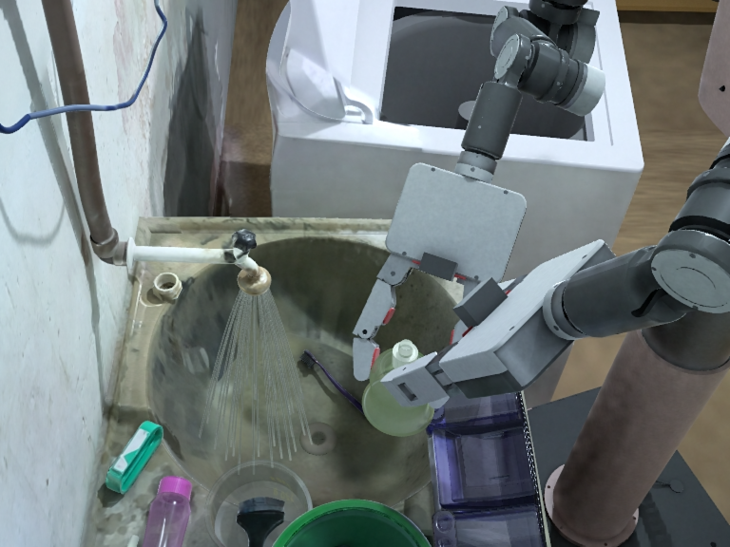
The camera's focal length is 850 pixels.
<question>Compute the depth of the blue hanging cable near 135,93 in camera coordinates. Give it in centimeters. No need to be exact. Digits only.</question>
<answer>88</answer>
<question>Compute the depth of the white plastic appliance near 316,43 in camera coordinates. Give it in centimeters. No need to be exact. Digits only.</question>
<answer>142</answer>
<question>Compute the depth of the point at 111,126 in camera coordinates. Give it in centimeters. No need to be exact. Digits only.</question>
<answer>119</answer>
